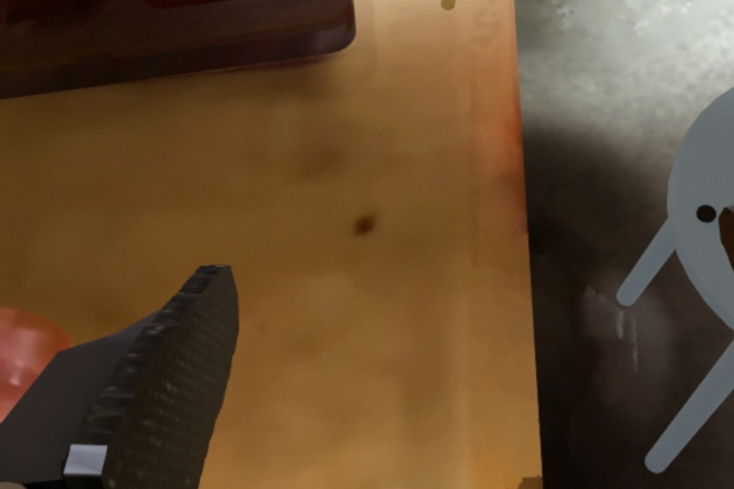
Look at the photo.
The lateral offset of pixel (0, 323) from the gripper fingertips is 14 cm left.
The hand-frame displacement from the fingertips to pixel (11, 377) is 13 cm left, 8 cm down and 10 cm forward.
Distance from the claw tips to pixel (35, 32) is estimated at 30 cm.
The along-axis distance from the fingertips to pixel (0, 323) works out to 11 cm.
Looking through the wrist camera, the vertical separation between the gripper's forward line and pixel (0, 323) is 7 cm down.
